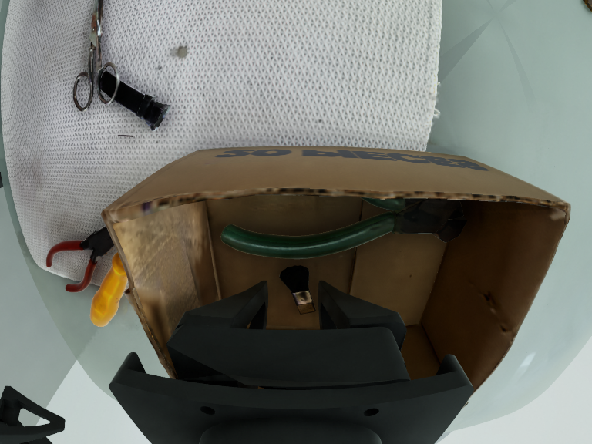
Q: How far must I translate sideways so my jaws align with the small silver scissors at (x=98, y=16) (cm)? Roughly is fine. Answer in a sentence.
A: The lateral shift required before the jaws line up with the small silver scissors at (x=98, y=16) is 13 cm to the left.
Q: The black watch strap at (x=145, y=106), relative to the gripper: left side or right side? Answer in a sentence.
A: Aligning the TCP with the black watch strap at (x=145, y=106) requires a shift to the left.
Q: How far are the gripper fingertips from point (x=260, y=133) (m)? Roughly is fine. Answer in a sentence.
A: The distance separating point (x=260, y=133) from the fingertips is 0.09 m.
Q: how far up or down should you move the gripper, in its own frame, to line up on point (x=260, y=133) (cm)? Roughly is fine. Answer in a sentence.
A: The up/down offset of point (x=260, y=133) from the tool axis, in the gripper's own frame, is 9 cm up.
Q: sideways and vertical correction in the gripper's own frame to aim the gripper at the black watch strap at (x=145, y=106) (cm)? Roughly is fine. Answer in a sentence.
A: The sideways and vertical offset from the gripper's axis to the black watch strap at (x=145, y=106) is 9 cm to the left and 11 cm up.
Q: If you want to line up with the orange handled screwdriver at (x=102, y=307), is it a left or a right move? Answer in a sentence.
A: To line up with the orange handled screwdriver at (x=102, y=307), the gripper must shift left.
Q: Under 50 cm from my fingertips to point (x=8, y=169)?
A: yep
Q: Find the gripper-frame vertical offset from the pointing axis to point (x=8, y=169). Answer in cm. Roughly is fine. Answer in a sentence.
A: The up/down offset of point (x=8, y=169) from the tool axis, in the tool frame, is 9 cm up.
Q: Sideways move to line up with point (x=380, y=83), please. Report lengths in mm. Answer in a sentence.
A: Lining my fingers up with point (x=380, y=83) takes a sideways move of 48 mm to the right.
